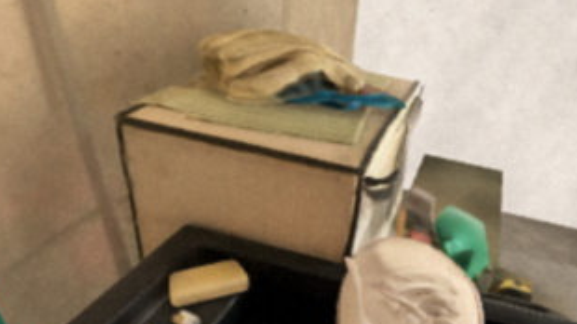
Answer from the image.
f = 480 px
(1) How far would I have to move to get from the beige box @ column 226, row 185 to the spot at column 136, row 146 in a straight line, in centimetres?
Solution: 12.2
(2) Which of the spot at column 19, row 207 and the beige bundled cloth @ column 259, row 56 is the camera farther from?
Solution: spot at column 19, row 207
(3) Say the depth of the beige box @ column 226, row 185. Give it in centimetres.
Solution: 64.1
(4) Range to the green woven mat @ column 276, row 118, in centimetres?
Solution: 68.5
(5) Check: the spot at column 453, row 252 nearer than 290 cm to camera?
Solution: Yep.
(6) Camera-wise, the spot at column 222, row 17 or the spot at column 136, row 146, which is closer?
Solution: spot at column 136, row 146
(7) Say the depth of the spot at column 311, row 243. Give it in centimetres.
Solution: 62.5
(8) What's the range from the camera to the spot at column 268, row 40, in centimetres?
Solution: 70.3
